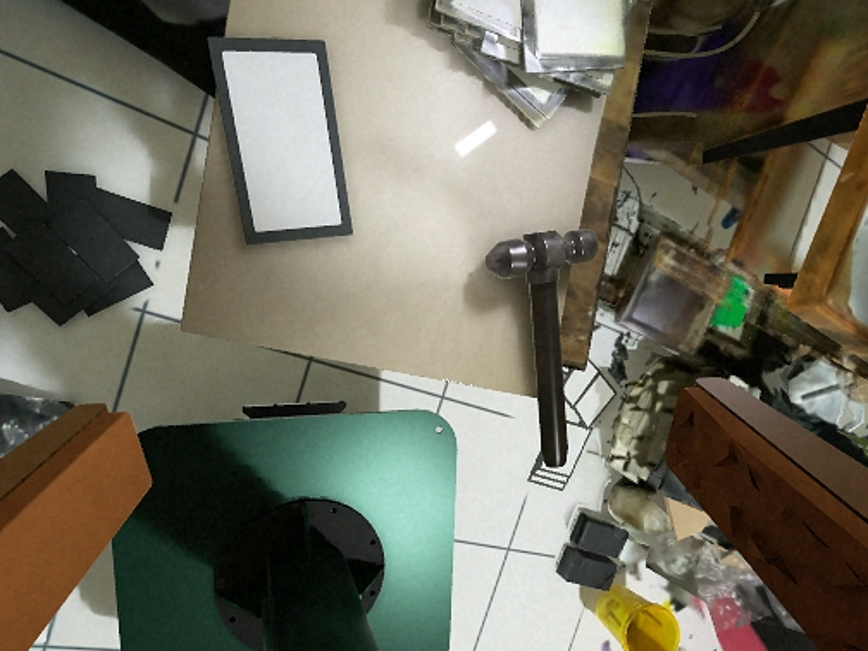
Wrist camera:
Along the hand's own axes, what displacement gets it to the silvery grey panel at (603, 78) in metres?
Right by 0.140 m, up by 0.080 m, forward by 0.329 m.
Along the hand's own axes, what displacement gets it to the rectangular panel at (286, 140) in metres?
Left by 0.071 m, up by 0.040 m, forward by 0.268 m.
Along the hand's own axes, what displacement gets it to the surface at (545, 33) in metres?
Right by 0.092 m, up by 0.102 m, forward by 0.312 m.
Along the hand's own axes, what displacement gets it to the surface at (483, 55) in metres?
Right by 0.053 m, up by 0.091 m, forward by 0.320 m.
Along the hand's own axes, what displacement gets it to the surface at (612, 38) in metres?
Right by 0.142 m, up by 0.103 m, forward by 0.330 m.
